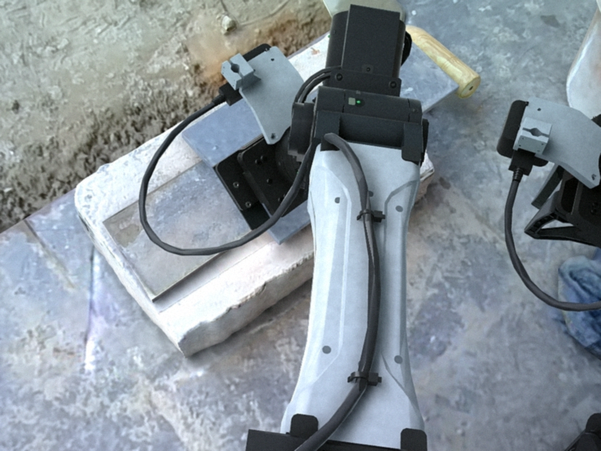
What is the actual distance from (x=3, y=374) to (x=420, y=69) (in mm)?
538

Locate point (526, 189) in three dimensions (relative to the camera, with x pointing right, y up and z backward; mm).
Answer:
(266, 42, -796)

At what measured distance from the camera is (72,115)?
0.89 m

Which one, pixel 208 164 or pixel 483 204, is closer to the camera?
pixel 208 164

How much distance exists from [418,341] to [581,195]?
25.9 centimetres

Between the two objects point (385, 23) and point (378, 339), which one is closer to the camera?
point (378, 339)

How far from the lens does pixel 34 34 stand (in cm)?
93.6

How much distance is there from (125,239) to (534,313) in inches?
17.17

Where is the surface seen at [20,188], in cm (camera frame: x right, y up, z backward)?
(-34.8, 4.5, -83.7)

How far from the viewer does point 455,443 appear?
665 mm

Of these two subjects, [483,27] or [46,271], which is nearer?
[46,271]

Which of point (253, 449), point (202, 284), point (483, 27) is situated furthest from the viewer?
point (483, 27)

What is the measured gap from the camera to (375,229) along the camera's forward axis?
357 millimetres

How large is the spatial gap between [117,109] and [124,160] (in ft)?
0.79

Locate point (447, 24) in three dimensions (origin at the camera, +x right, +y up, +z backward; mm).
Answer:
(195, 266, -896)

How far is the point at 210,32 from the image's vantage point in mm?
963

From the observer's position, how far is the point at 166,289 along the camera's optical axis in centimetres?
61.7

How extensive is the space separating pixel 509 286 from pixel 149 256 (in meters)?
0.39

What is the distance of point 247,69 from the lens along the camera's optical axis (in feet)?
1.77

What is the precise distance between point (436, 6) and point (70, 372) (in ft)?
2.12

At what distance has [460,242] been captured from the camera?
0.76m

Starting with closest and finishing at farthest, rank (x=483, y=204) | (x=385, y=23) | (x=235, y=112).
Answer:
(x=385, y=23)
(x=235, y=112)
(x=483, y=204)

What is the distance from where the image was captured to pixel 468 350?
706mm
